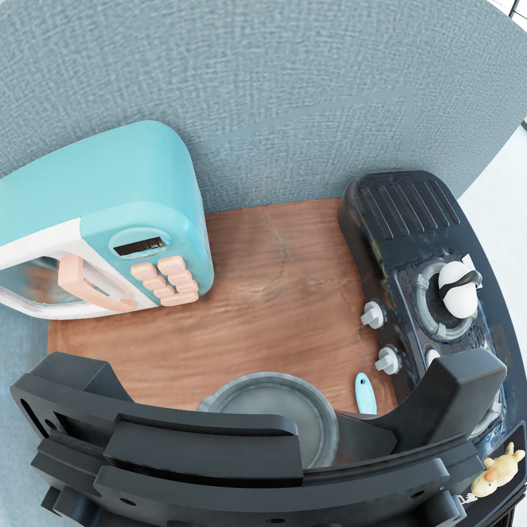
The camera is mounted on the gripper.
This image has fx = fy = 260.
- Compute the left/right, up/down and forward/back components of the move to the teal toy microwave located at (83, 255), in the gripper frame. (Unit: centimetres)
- Move 11.0 centimeters left, 9.5 centimeters up and 2.0 centimeters forward.
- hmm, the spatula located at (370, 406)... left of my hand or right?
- Easy: right.
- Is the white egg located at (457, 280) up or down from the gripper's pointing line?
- To aim directly at the white egg located at (457, 280), the end effector must shift, in its own frame, up.
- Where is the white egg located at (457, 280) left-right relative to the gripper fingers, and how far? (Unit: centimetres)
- 17.3 centimeters right.
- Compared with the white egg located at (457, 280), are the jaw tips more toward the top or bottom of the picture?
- The jaw tips are closer to the bottom edge than the white egg located at (457, 280).
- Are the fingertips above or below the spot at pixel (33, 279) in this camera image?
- The fingertips appear below the spot at pixel (33, 279) in the camera image.
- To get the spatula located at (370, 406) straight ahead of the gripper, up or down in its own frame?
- In the gripper's frame, pointing straight at the spatula located at (370, 406) requires the gripper to move down.
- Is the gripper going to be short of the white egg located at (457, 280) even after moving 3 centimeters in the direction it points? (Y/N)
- Y
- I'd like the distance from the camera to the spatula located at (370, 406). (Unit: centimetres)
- Somewhere near 20.6 centimeters.
